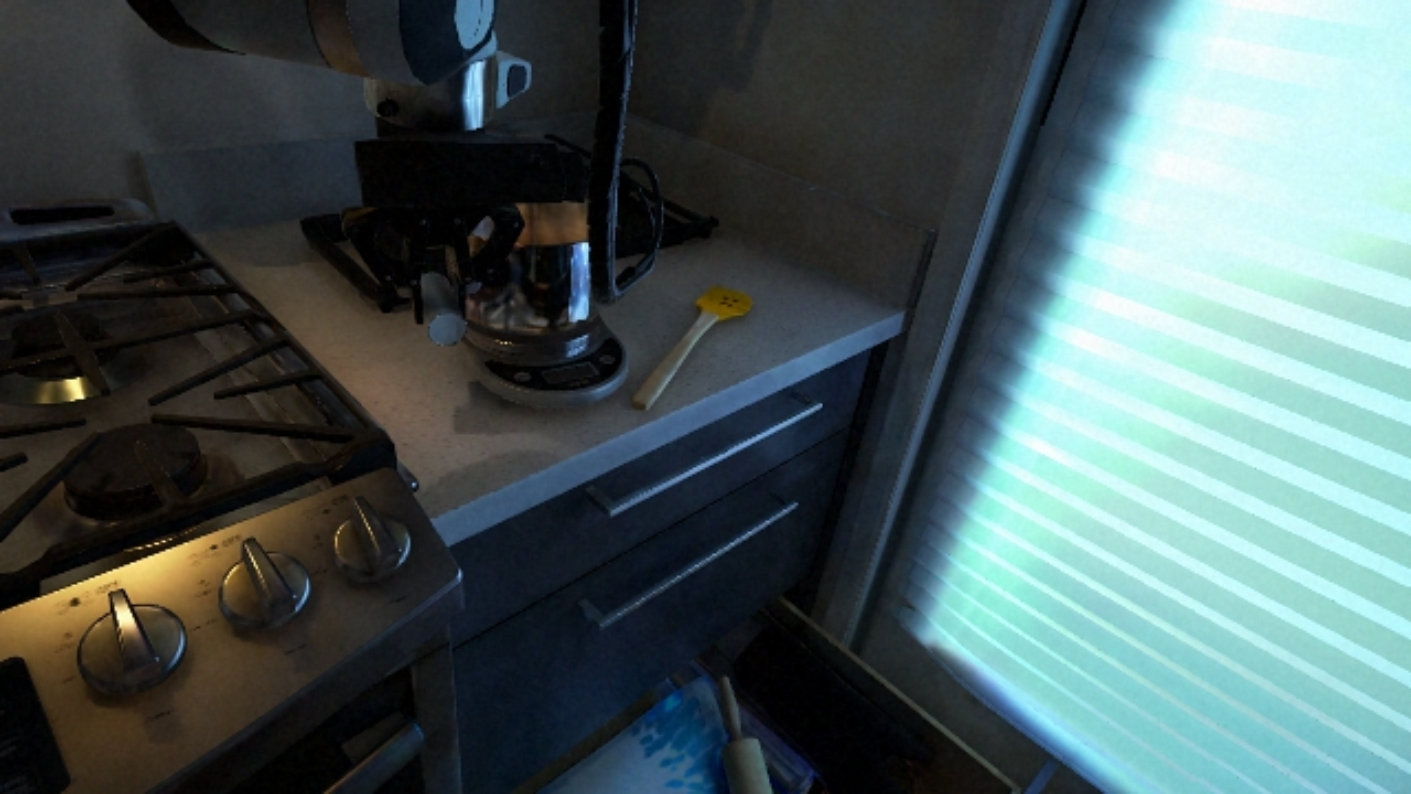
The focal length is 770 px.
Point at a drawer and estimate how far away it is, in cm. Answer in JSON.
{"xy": [638, 612], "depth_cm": 95.6}
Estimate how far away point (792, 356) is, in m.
0.89
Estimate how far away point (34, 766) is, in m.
0.41
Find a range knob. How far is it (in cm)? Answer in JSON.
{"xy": [382, 537], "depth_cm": 51.3}
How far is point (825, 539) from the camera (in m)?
1.29
